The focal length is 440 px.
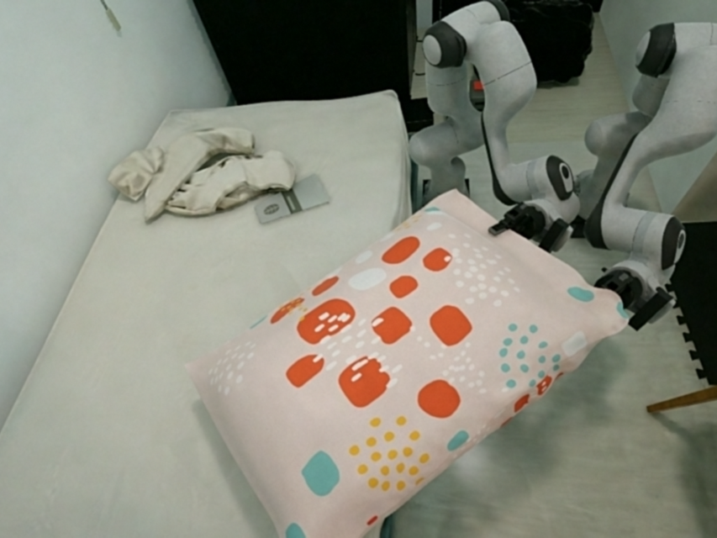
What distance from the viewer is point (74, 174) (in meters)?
1.252

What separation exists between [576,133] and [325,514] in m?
1.793

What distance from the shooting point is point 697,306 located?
1.411 m

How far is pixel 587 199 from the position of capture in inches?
58.43

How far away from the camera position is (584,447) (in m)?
1.250

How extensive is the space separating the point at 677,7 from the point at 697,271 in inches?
34.76

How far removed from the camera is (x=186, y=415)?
980mm

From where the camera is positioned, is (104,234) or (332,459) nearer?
(332,459)

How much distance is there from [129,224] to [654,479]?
1620mm

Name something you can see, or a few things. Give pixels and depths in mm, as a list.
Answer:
- beige crumpled cloth (239, 185): 1301 mm
- pink patterned pillow (326, 419): 660 mm
- grey printed packet (265, 210): 1267 mm

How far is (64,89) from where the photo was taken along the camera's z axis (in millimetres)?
1211

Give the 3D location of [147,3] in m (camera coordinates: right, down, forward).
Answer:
(-0.766, -0.961, 1.569)

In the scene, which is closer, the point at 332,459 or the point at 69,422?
the point at 332,459

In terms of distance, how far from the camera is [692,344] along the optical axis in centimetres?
136.3

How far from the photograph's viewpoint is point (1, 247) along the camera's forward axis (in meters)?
1.034

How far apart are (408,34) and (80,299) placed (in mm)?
1578

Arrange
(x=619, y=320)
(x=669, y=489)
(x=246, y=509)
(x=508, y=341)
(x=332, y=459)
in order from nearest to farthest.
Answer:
(x=332, y=459) < (x=508, y=341) < (x=619, y=320) < (x=246, y=509) < (x=669, y=489)

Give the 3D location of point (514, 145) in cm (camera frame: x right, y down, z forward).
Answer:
(64.4, -51.4, 187.1)
